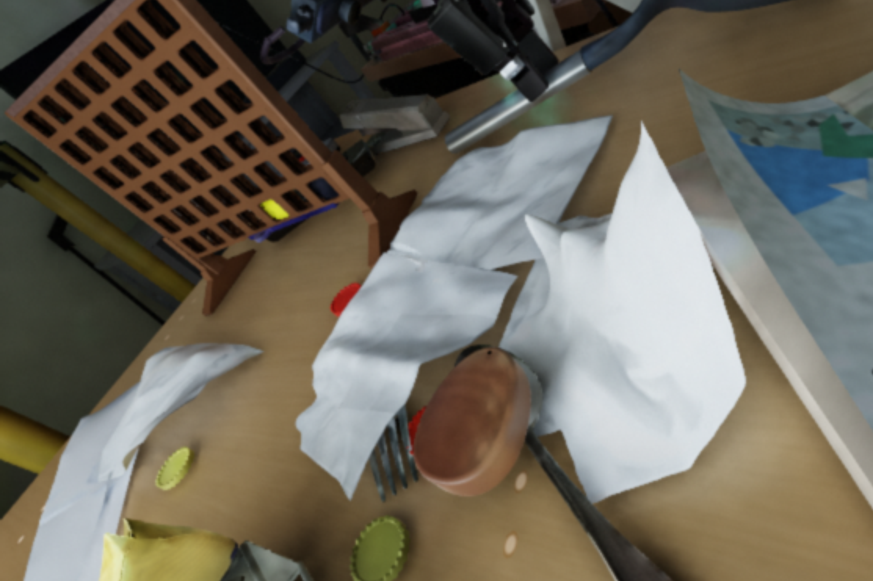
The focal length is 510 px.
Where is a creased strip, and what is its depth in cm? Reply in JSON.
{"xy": [450, 299], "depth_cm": 33.3}
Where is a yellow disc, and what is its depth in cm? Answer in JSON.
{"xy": [381, 561], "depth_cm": 24.2}
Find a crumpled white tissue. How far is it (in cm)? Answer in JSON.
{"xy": [668, 359], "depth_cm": 20.6}
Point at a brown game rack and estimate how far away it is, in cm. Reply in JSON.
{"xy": [195, 249], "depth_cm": 56.6}
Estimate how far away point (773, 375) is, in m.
0.21
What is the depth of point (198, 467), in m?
0.39
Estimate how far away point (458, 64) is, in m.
0.91
